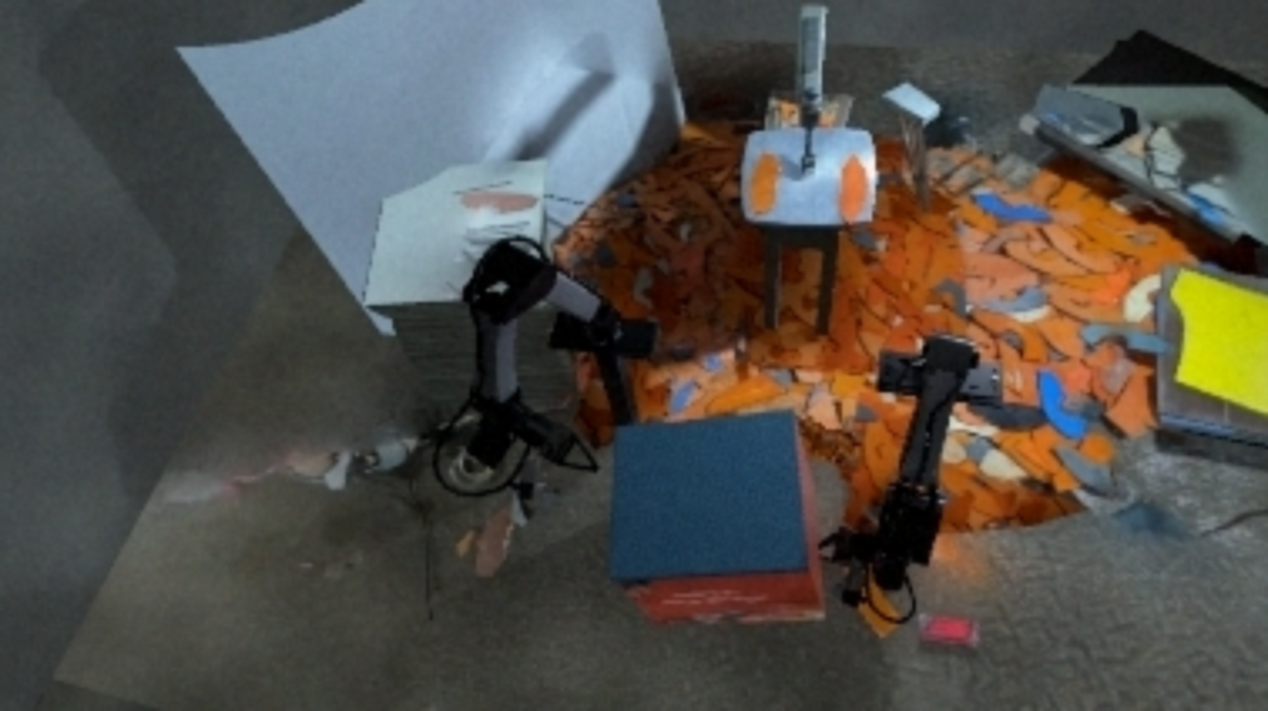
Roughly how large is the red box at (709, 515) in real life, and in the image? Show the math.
True size ≈ 41.0 cm
Opposite edges: (700, 419), (721, 623)
Apparent size = √((721 − 700)² + (623 − 419)²) = 205 px
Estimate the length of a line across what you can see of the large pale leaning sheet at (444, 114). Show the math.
True size ≈ 102.4 cm
Opposite edges: (281, 193), (660, 11)
Apparent size = √((660 − 281)² + (193 − 11)²) = 420 px
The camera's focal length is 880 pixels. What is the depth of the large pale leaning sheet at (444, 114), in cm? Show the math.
Depth = focal length × true size / apparent size = 880 × 102.4 / 420 = 214.6 cm
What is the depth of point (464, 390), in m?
2.136
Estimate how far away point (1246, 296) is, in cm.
192.8
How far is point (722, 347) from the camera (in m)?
2.117
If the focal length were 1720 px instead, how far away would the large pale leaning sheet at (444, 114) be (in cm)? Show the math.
Depth = focal length × true size / apparent size = 1720 × 102.4 / 420 = 419.4 cm
